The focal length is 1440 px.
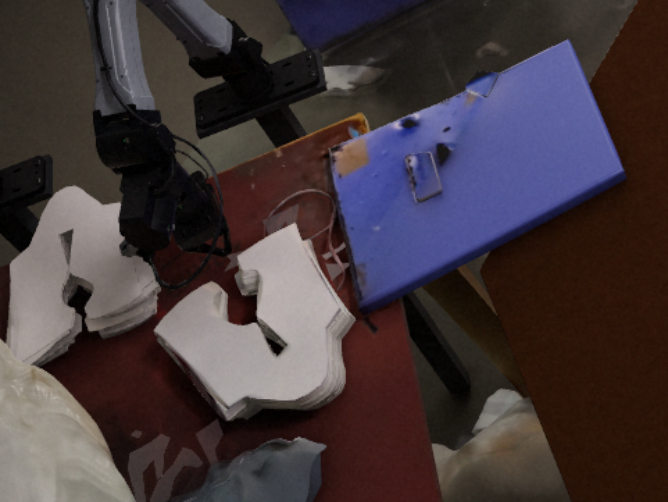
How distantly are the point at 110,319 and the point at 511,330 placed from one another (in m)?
0.58

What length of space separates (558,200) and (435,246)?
0.565 ft

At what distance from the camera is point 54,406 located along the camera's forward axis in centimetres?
184.7

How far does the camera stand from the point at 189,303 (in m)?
1.96

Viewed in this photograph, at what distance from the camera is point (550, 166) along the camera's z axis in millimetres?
1887

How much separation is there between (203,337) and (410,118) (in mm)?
423

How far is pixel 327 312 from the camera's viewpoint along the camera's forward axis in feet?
6.11

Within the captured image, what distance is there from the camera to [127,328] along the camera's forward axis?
2.05 metres

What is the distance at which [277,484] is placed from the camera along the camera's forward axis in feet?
5.83

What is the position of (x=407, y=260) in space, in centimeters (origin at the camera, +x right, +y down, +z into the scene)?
(9.6, 1.3, 189.2)

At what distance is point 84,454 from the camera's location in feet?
5.91

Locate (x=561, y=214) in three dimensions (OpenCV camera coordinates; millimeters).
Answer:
(296, -47, 1866)

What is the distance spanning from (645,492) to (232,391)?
1.771 feet

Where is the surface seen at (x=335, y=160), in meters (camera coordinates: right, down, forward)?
(0.002, -0.127, 2.037)

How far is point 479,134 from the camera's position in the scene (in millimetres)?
1966

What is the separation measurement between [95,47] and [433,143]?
481 mm

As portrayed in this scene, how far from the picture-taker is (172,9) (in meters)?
1.95
